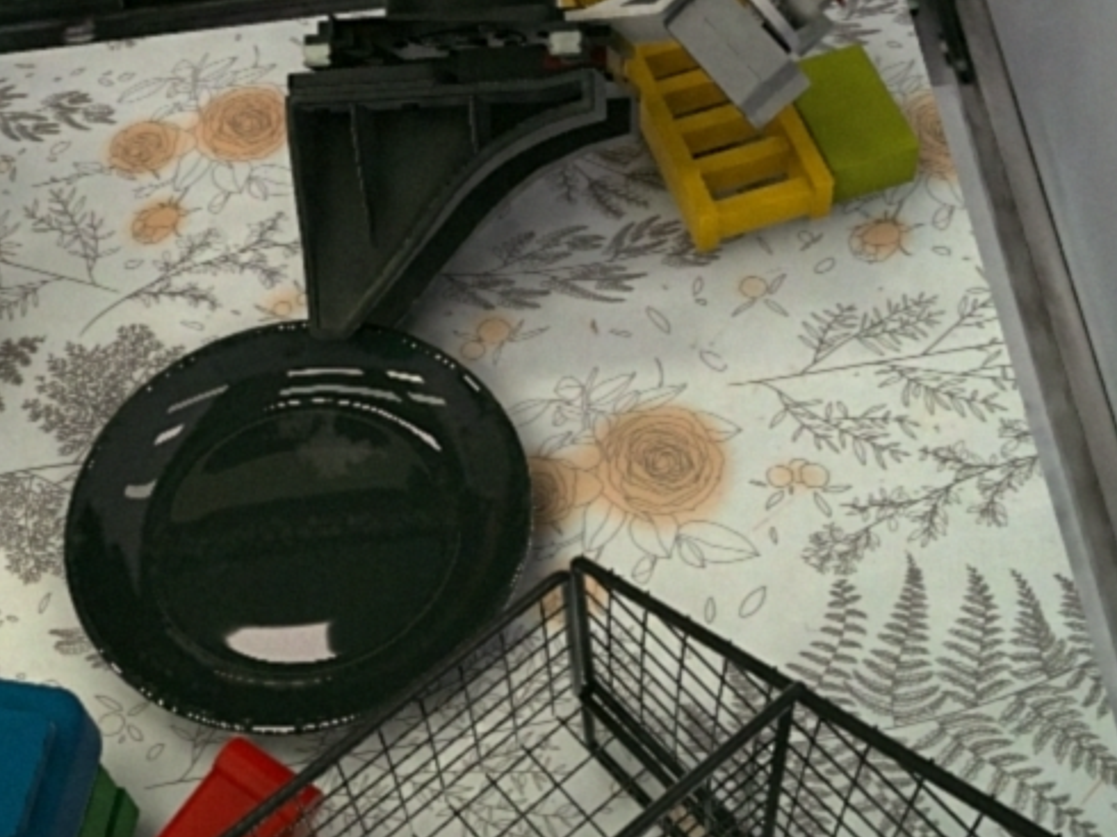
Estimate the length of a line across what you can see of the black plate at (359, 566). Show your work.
Real size ≈ 15.3 cm
Opposite edges: (109, 666), (476, 376)
Size in pixels = √((476 − 109)² + (666 − 376)²) = 468 px
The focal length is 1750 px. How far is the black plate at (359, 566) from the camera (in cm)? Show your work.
Distance from the camera = focal length × real size ÷ size in pixels = 1750 × 15.3 ÷ 468 = 57.2 cm
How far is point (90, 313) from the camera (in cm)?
64.7
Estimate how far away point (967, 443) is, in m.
0.564
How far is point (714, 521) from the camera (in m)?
0.563
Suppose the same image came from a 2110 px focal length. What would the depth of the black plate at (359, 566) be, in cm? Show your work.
Distance from the camera = focal length × real size ÷ size in pixels = 2110 × 15.3 ÷ 468 = 69.0 cm
